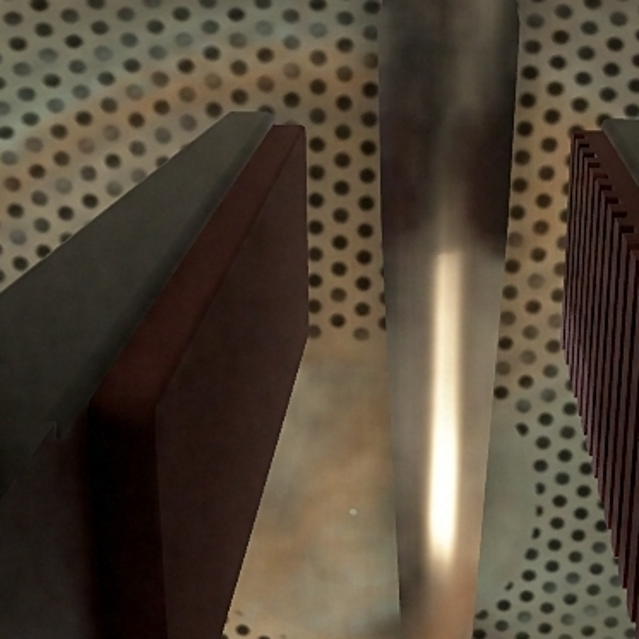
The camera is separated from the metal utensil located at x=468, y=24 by 14.2 cm.
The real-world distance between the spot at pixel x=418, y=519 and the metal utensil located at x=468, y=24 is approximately 5.7 cm.
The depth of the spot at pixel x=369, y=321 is 17.3 cm.
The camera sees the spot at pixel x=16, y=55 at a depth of 15.7 cm.
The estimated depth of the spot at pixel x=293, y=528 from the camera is 18.6 cm.
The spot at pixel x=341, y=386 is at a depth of 17.7 cm.
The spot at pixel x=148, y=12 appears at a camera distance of 15.5 cm.
